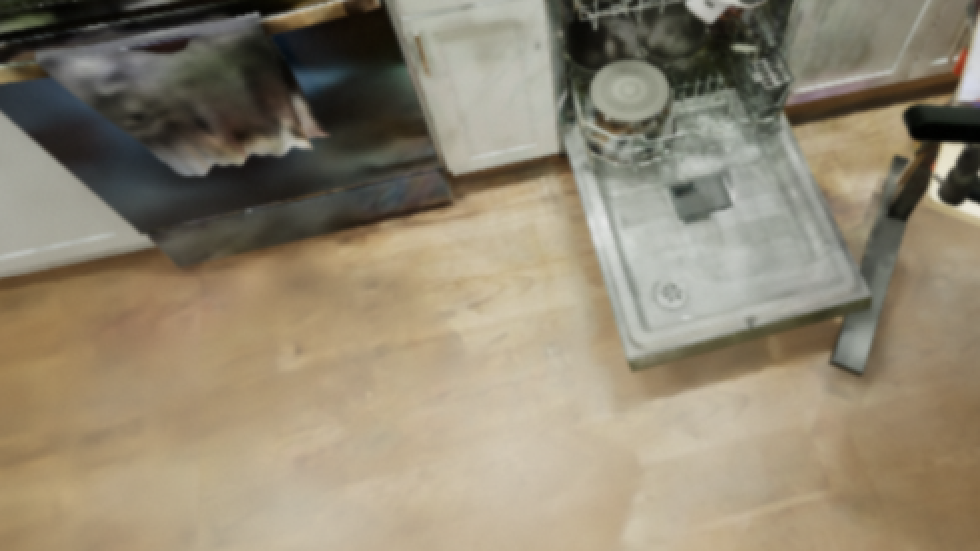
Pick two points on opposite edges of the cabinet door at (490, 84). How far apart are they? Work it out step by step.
Real span ≈ 29.2 cm
Endpoints: (427, 96), (550, 73)
Span in pixels = √((550 - 427)² + (96 - 73)²) = 125 px
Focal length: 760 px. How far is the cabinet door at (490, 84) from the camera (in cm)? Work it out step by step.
Depth = focal length · real span / span in pixels = 760 · 29.2 / 125 = 177.5 cm
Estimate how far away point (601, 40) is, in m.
2.002
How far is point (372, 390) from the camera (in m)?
1.887
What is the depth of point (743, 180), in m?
1.967
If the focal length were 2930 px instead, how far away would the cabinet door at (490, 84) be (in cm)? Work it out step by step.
Depth = focal length · real span / span in pixels = 2930 · 29.2 / 125 = 684.4 cm
